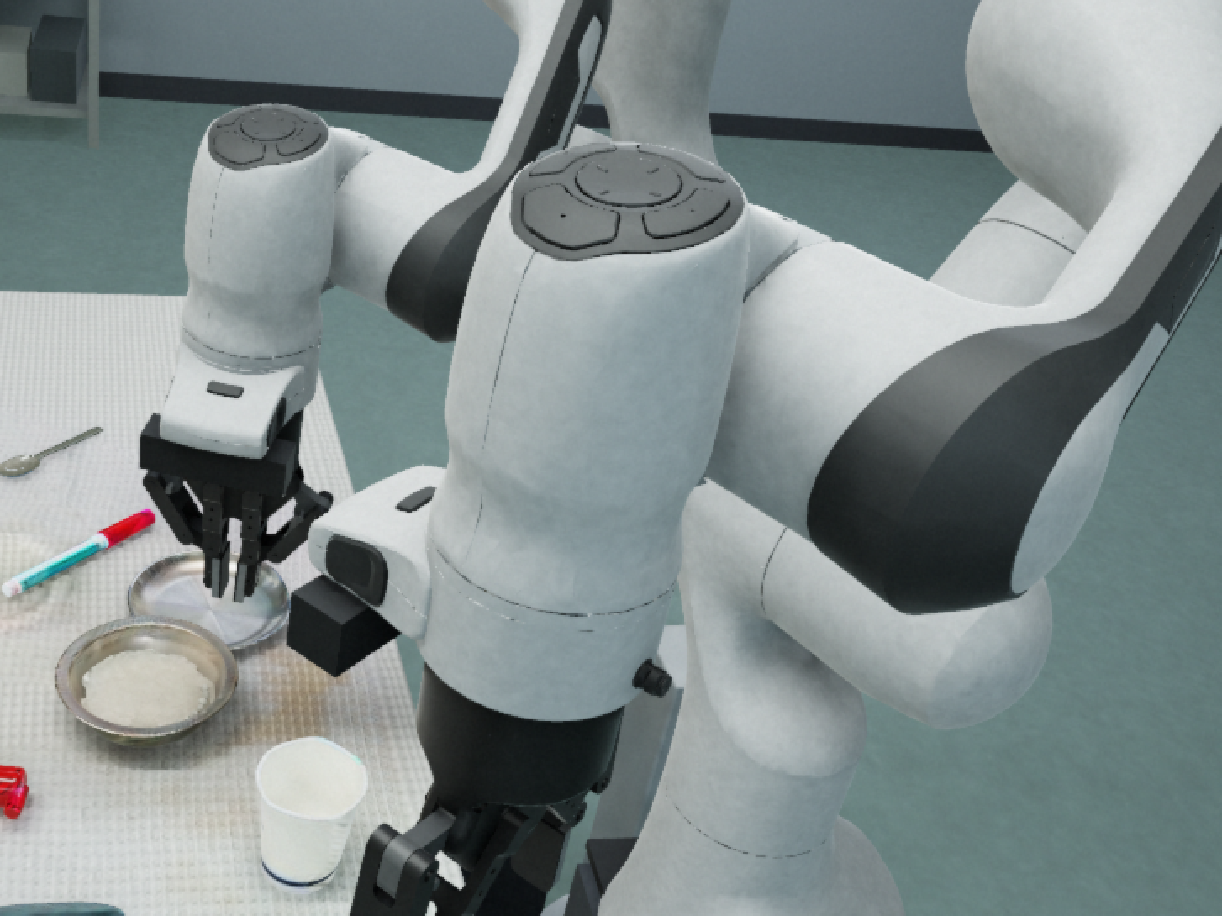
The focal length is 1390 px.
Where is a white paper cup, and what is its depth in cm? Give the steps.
Location: (301, 782)
Opposite edges: (311, 736), (311, 892)
Apparent span = 892 - 736 = 156 px
Physical span ≈ 10.3 cm
Distance = focal length · physical span / apparent span = 1390 · 10.3 / 156 = 91.8 cm
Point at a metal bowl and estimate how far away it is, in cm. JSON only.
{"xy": [217, 659], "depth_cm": 108.3}
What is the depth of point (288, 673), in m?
1.129
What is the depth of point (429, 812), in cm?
50.7
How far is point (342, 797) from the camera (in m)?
0.958
